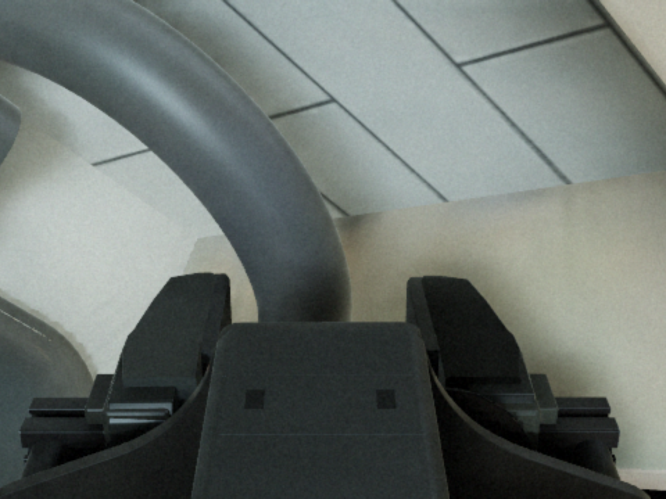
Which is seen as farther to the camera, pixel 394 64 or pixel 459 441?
pixel 394 64

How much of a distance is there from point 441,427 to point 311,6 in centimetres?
10.7

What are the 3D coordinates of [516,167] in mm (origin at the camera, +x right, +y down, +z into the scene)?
(44, -20, 251)

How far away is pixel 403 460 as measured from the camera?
11.7cm

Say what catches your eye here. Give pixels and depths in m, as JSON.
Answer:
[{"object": "gray cylinder", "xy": [3, 119], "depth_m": 0.264}]

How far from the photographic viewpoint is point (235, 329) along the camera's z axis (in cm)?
14.3

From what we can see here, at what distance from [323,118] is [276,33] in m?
0.032

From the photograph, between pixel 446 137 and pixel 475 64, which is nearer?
pixel 475 64

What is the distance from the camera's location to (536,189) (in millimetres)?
257

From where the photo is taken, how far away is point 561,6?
19.8 centimetres

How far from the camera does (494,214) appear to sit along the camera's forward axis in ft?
0.861

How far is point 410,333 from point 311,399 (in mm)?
20

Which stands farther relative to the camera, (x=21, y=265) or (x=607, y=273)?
(x=21, y=265)

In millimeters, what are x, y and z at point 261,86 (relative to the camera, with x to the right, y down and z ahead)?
(-17, -40, 256)

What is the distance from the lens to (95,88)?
0.185m

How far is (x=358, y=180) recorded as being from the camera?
0.926 feet

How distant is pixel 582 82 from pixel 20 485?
0.134 meters

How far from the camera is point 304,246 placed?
196 millimetres
